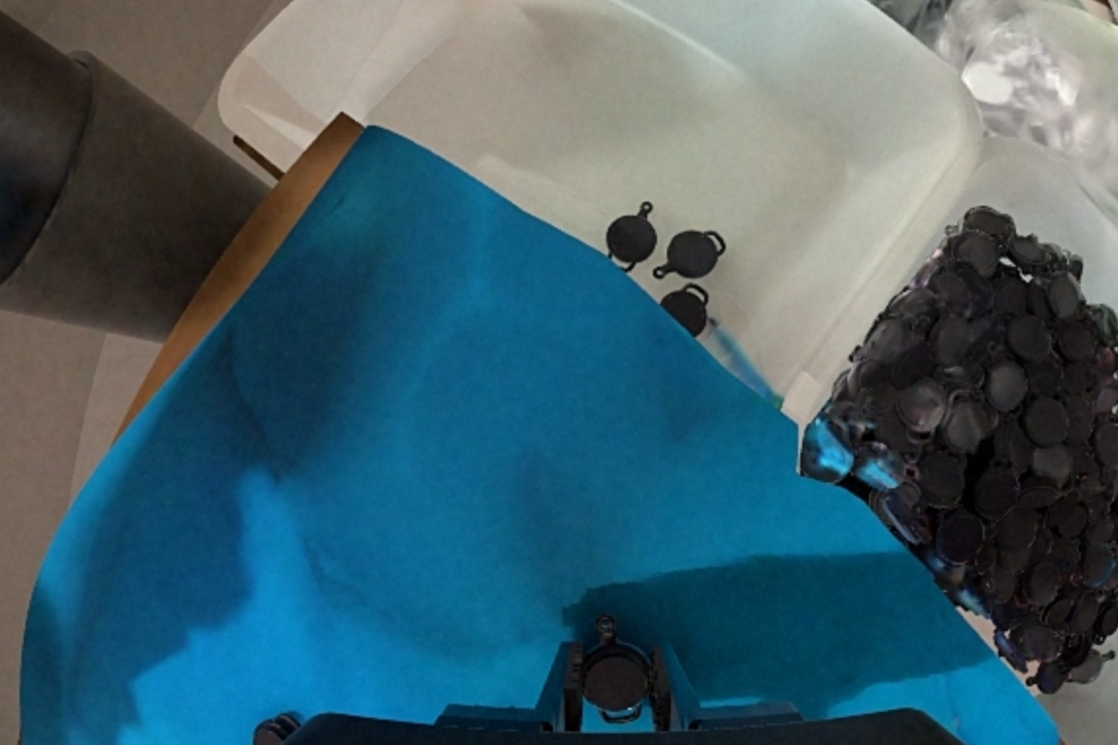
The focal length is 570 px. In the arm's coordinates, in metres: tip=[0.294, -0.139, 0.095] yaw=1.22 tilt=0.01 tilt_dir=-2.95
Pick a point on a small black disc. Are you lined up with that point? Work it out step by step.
Small black disc: pixel (867, 395)
Spot straight below the gripper: (614, 663)
Error right in the picture ≈ 0.106 m
Error up in the picture ≈ 0.098 m
Picture right, in the arm's axes = (cos(yaw), sin(yaw)) = (cos(1.22), sin(1.22)) = (0.344, 0.939)
Picture up, in the arm's axes = (-sin(yaw), cos(yaw)) = (-0.939, 0.344)
Move = error right * picture right + error up * picture up = 0.106 * (0.344, 0.939) + 0.098 * (-0.939, 0.344) = (-0.056, 0.133) m
Goal = tip + move = (0.294, -0.139) + (-0.056, 0.133) = (0.238, -0.006) m
Distance to move = sqrt((-0.056)^2 + 0.133^2) = 0.144 m
Lined up (within 0.02 m)? 0.144 >= 0.02, so no
